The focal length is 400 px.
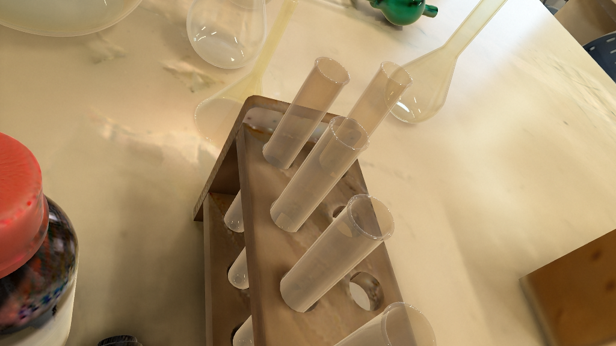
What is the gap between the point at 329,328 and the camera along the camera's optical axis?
12.0 cm

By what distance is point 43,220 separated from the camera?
0.315 ft

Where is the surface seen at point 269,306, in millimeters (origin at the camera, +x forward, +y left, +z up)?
(115, 11, -39)

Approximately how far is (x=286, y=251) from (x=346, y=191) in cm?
4.2

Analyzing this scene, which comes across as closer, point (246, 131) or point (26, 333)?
point (26, 333)

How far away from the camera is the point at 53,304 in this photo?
105 mm

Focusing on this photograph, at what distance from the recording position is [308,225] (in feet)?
0.462

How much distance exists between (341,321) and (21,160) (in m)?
0.095

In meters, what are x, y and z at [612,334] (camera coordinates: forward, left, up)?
(0.242, -0.184, -0.098)

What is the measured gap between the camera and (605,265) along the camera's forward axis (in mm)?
252

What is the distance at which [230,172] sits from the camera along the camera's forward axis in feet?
0.595

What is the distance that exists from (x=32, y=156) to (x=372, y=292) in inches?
4.36

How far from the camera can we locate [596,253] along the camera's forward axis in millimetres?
258

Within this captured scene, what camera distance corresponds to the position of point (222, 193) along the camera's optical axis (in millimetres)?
194

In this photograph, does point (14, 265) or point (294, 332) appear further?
point (294, 332)

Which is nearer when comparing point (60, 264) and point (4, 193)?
point (4, 193)

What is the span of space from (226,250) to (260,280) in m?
0.061
